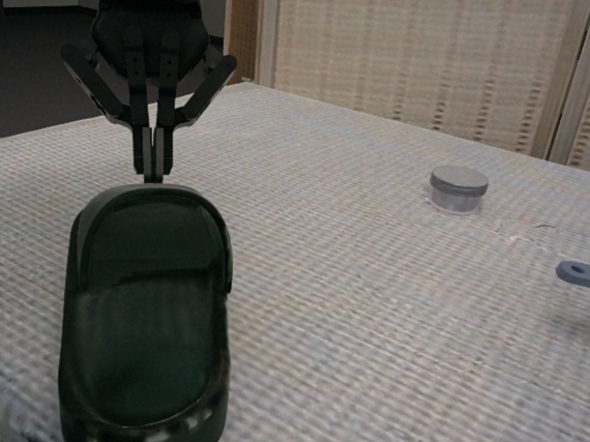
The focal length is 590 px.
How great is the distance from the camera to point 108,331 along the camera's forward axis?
1.119ft

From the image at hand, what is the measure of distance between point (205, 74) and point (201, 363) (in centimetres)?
22.2

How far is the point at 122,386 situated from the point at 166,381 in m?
0.022

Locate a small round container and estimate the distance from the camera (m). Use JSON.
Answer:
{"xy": [445, 203], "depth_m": 0.621}

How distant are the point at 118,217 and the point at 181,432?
24.3 centimetres

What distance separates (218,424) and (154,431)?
0.043 meters

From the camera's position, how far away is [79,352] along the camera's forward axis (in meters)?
0.314

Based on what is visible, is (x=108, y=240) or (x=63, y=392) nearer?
(x=63, y=392)

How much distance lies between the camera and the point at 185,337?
34.3 cm

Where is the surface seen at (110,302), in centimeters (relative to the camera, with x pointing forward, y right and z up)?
(36.8, -11.6, -5.1)

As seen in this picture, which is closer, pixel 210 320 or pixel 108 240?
pixel 210 320

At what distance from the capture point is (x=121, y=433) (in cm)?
26.4

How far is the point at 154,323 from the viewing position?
1.157 feet

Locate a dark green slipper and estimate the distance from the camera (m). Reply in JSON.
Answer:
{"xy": [114, 366], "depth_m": 0.314}

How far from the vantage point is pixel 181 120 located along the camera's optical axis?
1.410 ft

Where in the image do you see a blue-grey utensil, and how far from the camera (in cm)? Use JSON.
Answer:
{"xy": [584, 275], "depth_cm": 42.2}

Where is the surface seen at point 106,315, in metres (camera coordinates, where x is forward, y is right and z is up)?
(0.356, -0.115, -0.057)

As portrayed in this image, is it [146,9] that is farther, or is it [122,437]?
[146,9]

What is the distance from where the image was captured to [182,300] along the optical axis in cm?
37.7

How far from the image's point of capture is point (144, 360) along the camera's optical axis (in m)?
0.321
